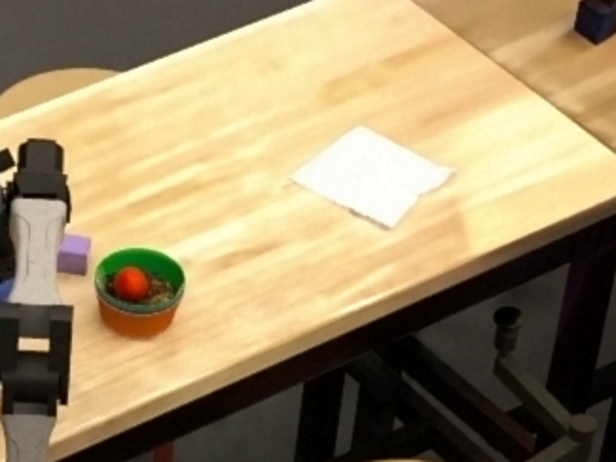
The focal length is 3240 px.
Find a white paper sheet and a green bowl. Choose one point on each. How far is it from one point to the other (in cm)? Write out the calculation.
White paper sheet: at (398, 177), depth ≈ 454.9 cm
Green bowl: at (156, 264), depth ≈ 431.3 cm
Gap across the image ≈ 37.5 cm
Depth gap = 454.9 - 431.3 = 23.6 cm
Straight-line distance = sqrt(gap across the image^2 + depth gap^2) = sqrt(37.5^2 + 23.6^2) = 44.3 cm
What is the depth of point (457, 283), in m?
4.440
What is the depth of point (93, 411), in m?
4.165
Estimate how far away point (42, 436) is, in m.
3.773
